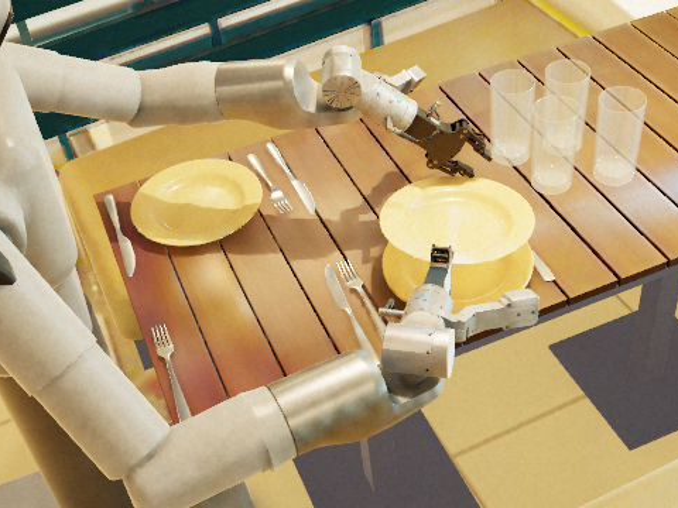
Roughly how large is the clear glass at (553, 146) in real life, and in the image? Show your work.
Actual size ≈ 16.3 cm
Edges: (551, 194), (557, 94)
Apparent size = √((557 - 551)² + (194 - 94)²) = 100 px
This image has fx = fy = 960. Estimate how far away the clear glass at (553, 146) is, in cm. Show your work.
Depth = focal length × actual size / apparent size = 960 × 16.3 / 100 = 156.5 cm
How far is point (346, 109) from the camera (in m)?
1.387
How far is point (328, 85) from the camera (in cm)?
134.8
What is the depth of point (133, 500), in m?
1.002
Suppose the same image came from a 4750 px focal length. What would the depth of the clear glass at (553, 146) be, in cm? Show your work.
Depth = focal length × actual size / apparent size = 4750 × 16.3 / 100 = 774.2 cm
